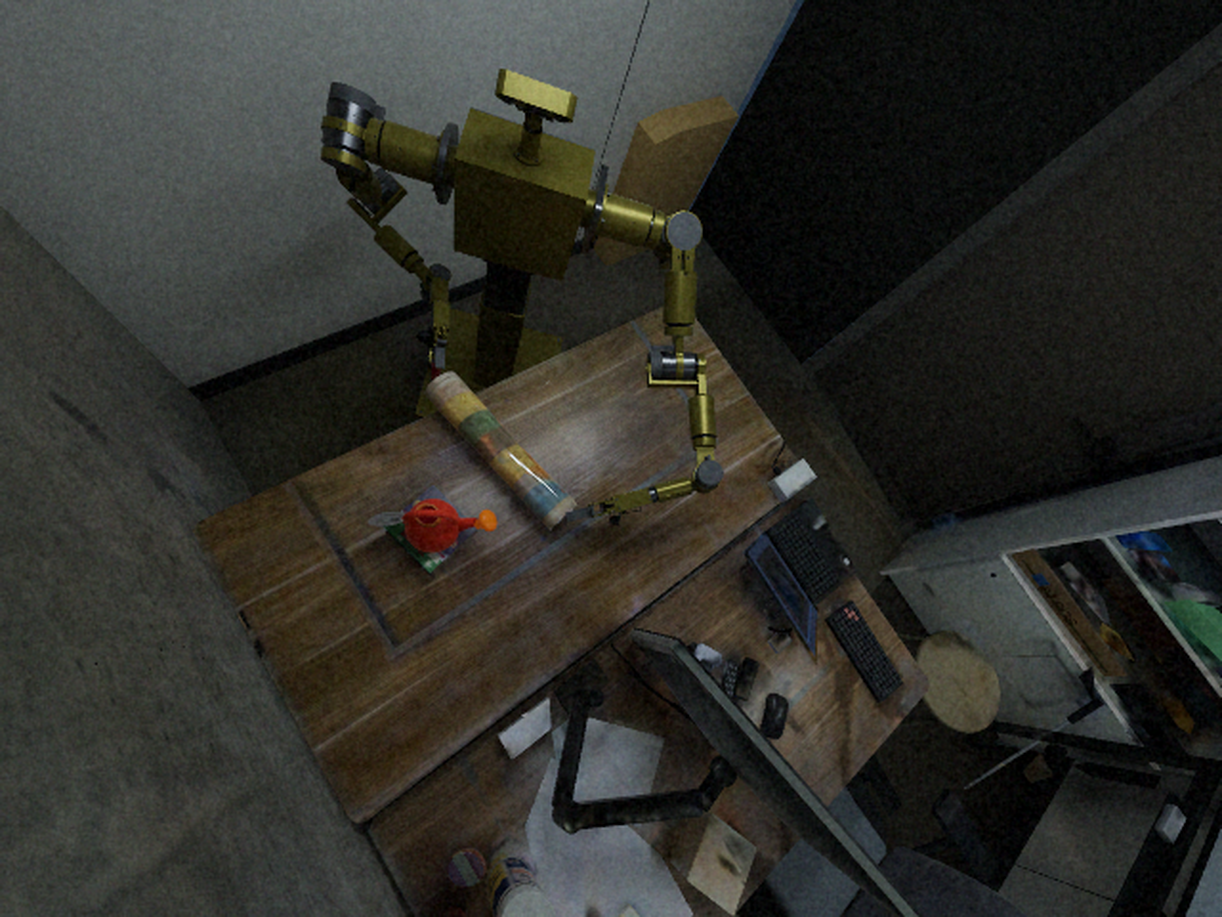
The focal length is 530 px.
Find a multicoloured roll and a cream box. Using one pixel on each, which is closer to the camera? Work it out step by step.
Multicoloured roll: pixel (518, 463), depth ≈ 132.3 cm
Cream box: pixel (730, 872), depth ≈ 119.1 cm
Depths: 119.1 < 132.3
Closer to the camera: cream box
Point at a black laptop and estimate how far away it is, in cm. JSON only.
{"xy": [804, 543], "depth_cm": 163.4}
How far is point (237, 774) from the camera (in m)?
0.774
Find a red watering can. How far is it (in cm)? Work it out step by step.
Location: (426, 520)
Opposite edges: (370, 525), (495, 525)
Size in the image = 495 − 370 = 125 px
Physical size ≈ 27.1 cm
Depth = focal length × physical size / size in the image = 530 × 27.1 / 125 = 114.9 cm
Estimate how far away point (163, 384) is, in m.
1.649
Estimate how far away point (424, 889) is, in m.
1.113
